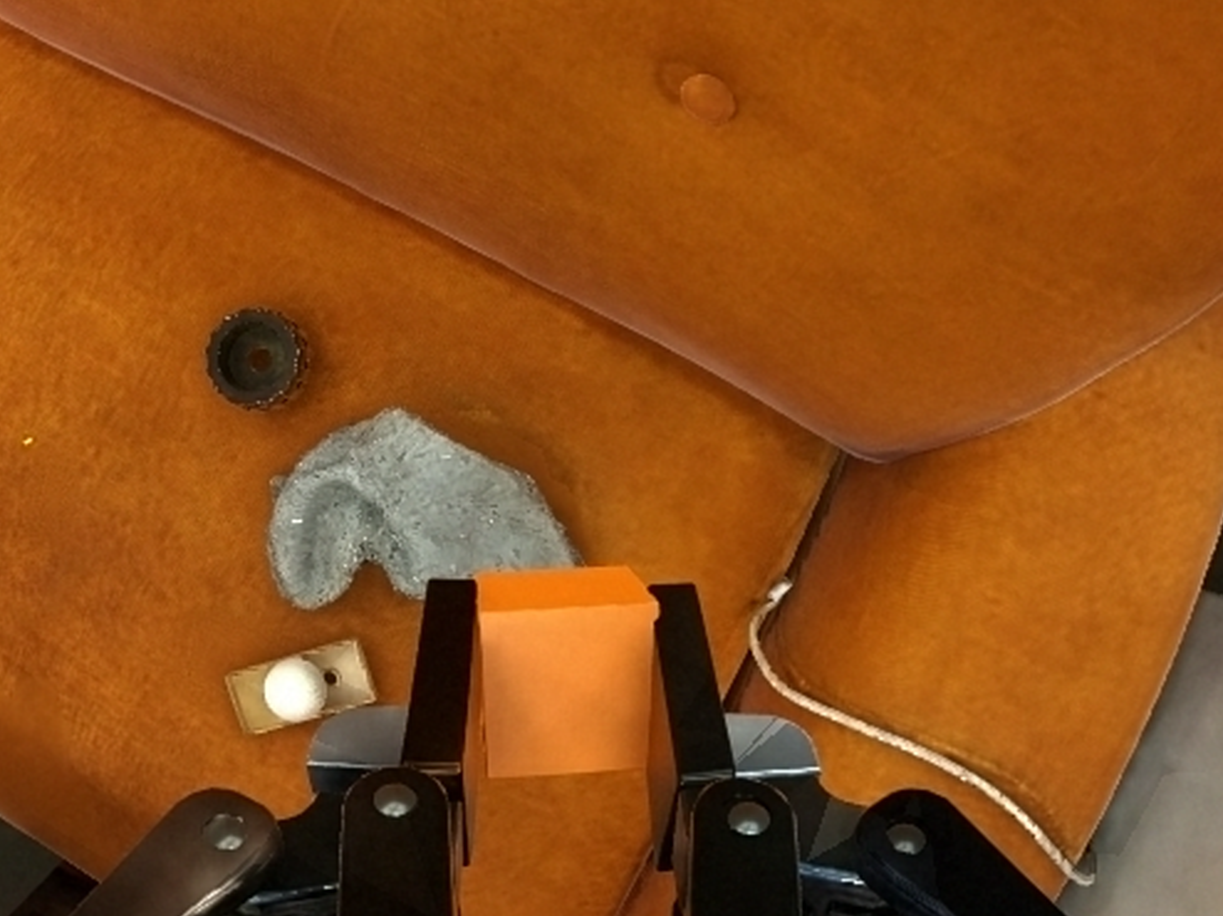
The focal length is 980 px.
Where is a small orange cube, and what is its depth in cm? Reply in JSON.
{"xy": [578, 687], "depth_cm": 13.4}
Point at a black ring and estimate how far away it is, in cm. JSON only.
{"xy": [251, 330], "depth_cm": 56.7}
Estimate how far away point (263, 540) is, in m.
0.579
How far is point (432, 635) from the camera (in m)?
0.131
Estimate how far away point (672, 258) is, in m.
0.438
